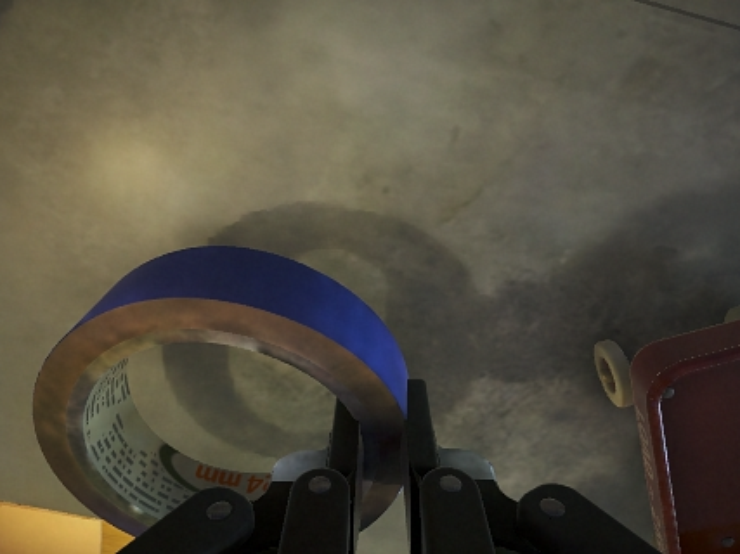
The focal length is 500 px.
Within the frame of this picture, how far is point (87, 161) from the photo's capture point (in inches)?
5.92

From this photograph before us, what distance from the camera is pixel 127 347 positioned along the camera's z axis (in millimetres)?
113

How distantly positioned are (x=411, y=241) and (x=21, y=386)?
0.149 metres

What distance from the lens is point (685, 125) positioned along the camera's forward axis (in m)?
0.142

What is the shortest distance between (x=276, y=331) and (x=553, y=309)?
98 millimetres

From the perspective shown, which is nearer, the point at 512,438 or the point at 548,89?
the point at 548,89

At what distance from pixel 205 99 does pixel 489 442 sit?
15.0 centimetres

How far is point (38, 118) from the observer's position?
0.480 ft

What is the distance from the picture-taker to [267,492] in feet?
0.341

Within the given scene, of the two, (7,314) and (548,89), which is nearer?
(548,89)

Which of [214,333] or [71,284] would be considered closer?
[214,333]

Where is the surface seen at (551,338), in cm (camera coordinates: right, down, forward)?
(6.2, 2.1, 16.7)

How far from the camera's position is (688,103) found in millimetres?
140

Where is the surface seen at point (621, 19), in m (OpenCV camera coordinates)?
(0.068, -0.070, 0.133)

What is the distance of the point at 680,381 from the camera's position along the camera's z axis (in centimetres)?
14.3

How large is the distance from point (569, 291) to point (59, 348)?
0.473 ft

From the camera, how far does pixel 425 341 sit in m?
0.169
